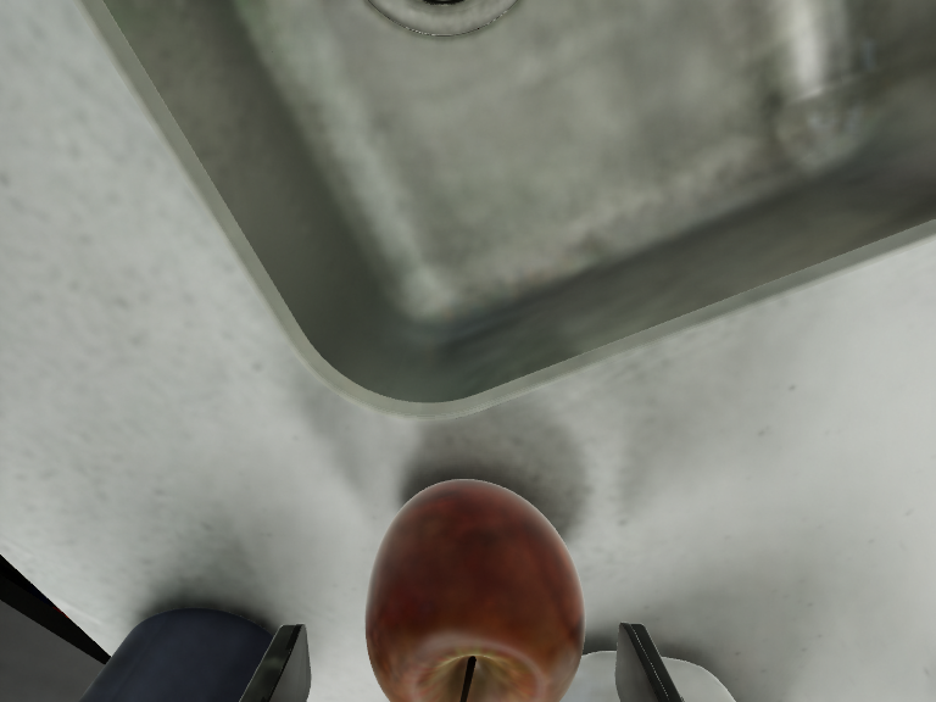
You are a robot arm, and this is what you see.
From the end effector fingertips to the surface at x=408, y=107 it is two hundred forty-six millimetres.
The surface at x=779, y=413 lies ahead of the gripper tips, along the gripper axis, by twenty millimetres.
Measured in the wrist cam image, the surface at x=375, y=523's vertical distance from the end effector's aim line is twelve millimetres up.
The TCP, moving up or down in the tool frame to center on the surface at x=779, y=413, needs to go fifty-eight millimetres up.
